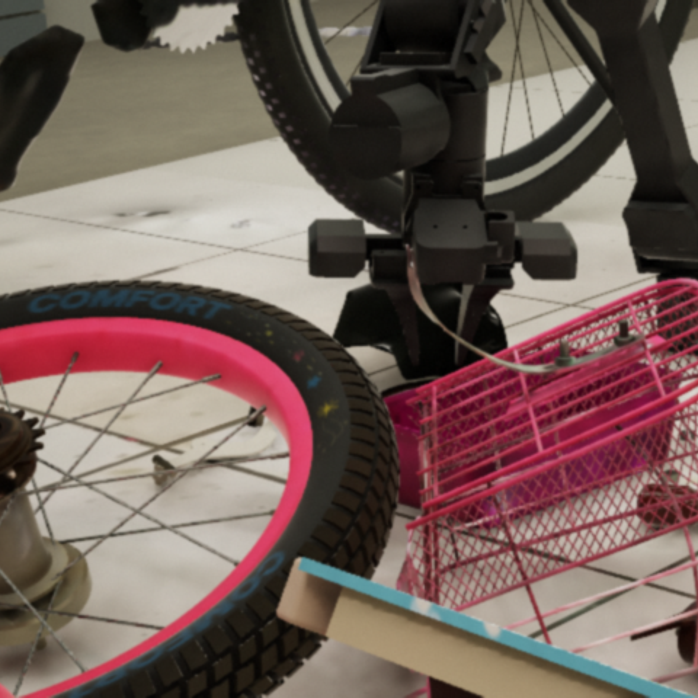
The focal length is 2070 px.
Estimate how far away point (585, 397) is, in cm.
112.8
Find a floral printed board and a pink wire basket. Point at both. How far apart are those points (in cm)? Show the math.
Floral printed board: at (336, 594), depth ≈ 66.6 cm
Pink wire basket: at (624, 341), depth ≈ 116.5 cm
Offset across the image ≈ 15.3 cm
Depth offset = 116.5 − 66.6 = 49.9 cm
Straight-line distance = √(offset across the image² + depth offset²) = √(15.3² + 49.9²) = 52.2 cm
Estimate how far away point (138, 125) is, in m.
3.22
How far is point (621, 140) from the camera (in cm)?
237.5
